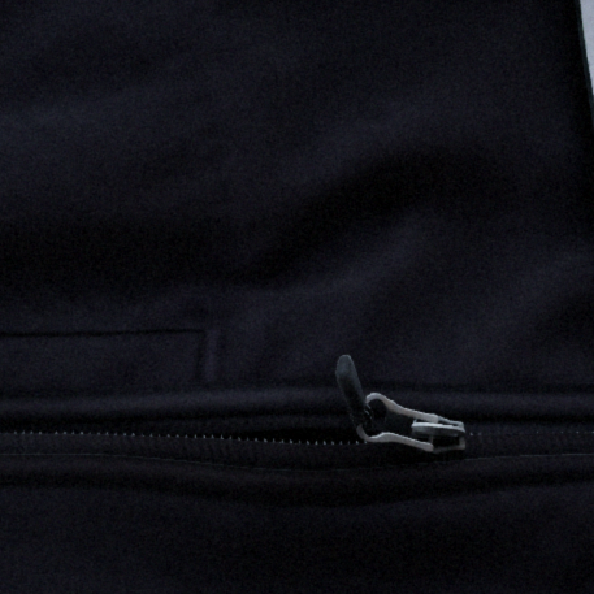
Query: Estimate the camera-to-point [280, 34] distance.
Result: 283 mm
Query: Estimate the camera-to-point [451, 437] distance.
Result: 246 mm
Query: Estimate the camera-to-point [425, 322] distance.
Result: 266 mm
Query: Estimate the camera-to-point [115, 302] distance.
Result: 267 mm
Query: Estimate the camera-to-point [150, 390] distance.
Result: 254 mm
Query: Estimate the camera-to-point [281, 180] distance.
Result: 264 mm
